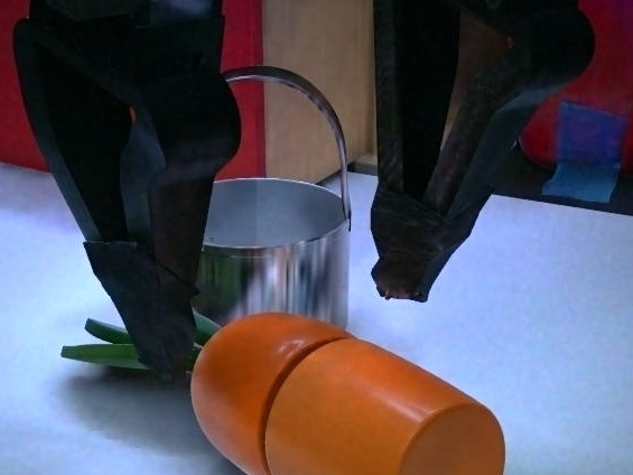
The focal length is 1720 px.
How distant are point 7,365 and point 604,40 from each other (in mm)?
254

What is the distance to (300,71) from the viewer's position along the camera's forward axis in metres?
0.57

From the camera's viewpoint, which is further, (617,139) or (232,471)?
(617,139)

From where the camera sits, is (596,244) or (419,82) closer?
(419,82)

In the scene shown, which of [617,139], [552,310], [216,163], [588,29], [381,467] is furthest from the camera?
[617,139]

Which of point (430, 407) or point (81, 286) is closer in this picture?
point (430, 407)

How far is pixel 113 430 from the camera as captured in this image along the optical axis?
0.43 metres

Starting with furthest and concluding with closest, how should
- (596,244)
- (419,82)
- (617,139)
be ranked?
(617,139), (596,244), (419,82)

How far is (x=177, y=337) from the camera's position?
357mm

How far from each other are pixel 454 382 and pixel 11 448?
11.9 centimetres

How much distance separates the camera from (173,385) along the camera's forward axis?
1.486 feet

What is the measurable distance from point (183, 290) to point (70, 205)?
0.03 metres

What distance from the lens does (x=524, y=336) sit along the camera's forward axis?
1.597 feet

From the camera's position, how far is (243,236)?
0.51 metres

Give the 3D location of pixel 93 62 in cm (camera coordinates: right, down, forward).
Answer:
(-4.2, -3.3, 32.2)

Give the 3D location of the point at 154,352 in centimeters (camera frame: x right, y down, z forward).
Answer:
(-3.5, 2.4, 36.5)

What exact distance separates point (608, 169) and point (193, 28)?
33.9 cm

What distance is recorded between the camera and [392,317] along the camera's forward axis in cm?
49.8

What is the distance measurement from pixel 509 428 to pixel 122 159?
149 mm

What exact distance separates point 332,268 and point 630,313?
9.4cm

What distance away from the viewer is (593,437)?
43.0 cm

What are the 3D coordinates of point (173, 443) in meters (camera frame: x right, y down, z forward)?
(-0.035, 0.051, 0.423)

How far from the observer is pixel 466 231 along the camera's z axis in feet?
1.32
